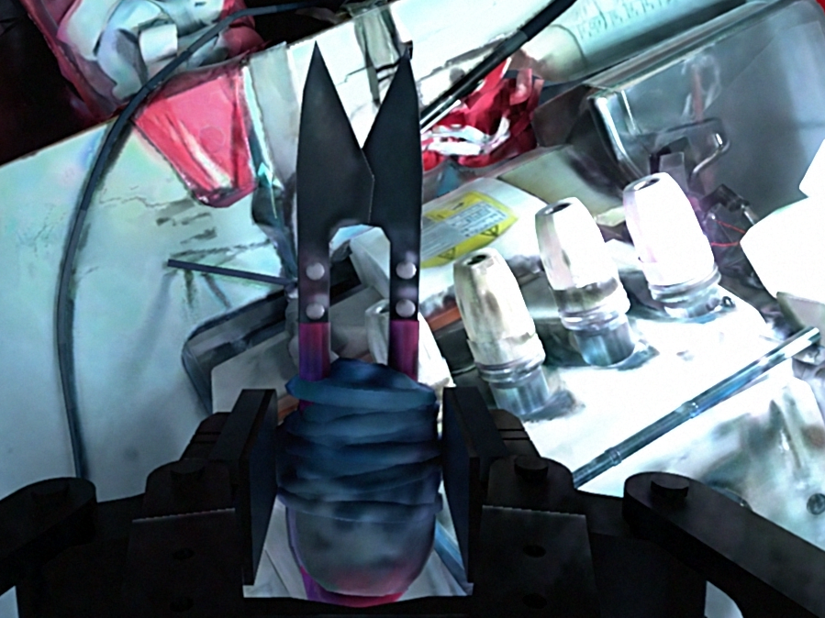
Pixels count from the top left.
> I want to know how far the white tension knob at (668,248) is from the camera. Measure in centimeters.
Approximately 22.8 cm.
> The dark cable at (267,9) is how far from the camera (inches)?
Approximately 17.0 in.
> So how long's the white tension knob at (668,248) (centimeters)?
Approximately 3.5 cm.
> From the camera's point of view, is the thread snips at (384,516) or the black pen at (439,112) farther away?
The black pen.
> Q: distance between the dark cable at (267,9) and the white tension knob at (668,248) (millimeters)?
Approximately 289 mm.
